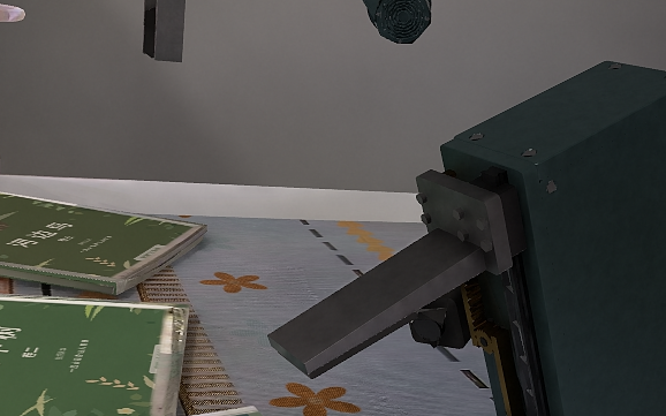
Tell me the distance from the camera to the spot at pixel <191, 410>. 47.9 centimeters.
How far from the camera would you say the spot at pixel <292, 343> is? 29.0 centimeters.
Compare the spot at pixel <103, 317> with the spot at pixel <653, 143>: which one is closer to the camera? The spot at pixel <653, 143>.
Need depth of the spot at pixel <343, 375> from the camera. 54.2 centimeters.
The spot at pixel <345, 371> is how far from the camera? 54.7 centimeters.
In the actual world, the spot at pixel <343, 375> is how far from the spot at pixel <191, 410>? 10.0 centimeters.
How far back from the lens is the spot at pixel <390, 373>? 55.0 centimeters.
